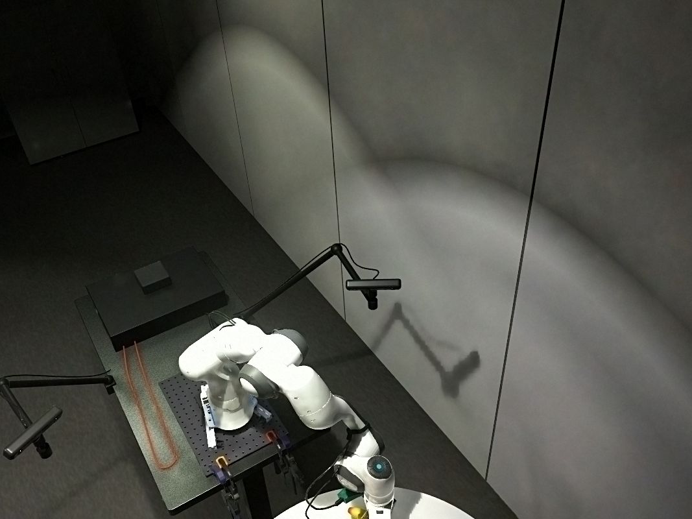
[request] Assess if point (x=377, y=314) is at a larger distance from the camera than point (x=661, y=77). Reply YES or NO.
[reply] YES
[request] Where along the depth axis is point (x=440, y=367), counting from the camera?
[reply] About 2.93 m
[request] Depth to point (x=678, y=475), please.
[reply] About 1.87 m
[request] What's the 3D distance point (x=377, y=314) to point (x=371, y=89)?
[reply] About 1.24 m
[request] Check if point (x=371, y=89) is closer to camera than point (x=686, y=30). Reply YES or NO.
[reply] NO
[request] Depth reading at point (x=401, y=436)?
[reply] About 3.18 m
